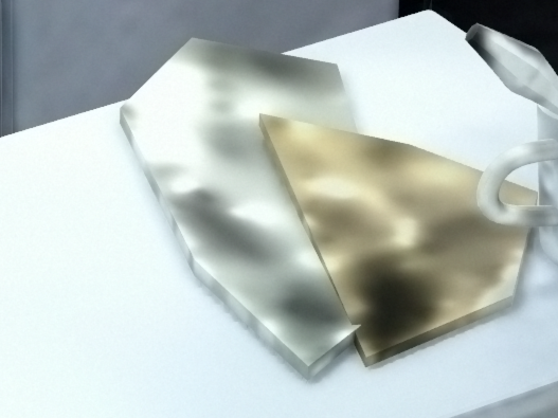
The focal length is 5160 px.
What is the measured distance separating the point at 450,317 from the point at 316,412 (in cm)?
9.5

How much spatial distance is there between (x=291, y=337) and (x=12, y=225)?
7.06 inches

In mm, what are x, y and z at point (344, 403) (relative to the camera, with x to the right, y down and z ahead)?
(29, 87, 2311)

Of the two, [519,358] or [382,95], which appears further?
[382,95]

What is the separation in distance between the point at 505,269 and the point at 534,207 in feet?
0.10

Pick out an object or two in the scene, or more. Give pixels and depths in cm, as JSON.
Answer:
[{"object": "grey spoon", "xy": [523, 78], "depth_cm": 235.0}, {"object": "mottled grey sheet", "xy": [251, 211], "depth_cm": 244.9}]

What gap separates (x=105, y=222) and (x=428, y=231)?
0.16m

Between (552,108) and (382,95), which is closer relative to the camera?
(552,108)

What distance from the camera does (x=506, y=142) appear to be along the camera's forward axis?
252.2 cm

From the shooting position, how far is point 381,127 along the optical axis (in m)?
2.54

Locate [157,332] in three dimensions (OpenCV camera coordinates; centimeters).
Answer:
(-5.6, 5.7, 236.8)

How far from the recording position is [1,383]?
233.0 centimetres

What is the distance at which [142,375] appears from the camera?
2335 millimetres

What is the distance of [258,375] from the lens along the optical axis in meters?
2.33

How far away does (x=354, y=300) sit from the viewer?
2.37 m

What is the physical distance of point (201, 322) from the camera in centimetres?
237.5

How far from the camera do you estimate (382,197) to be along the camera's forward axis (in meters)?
2.45
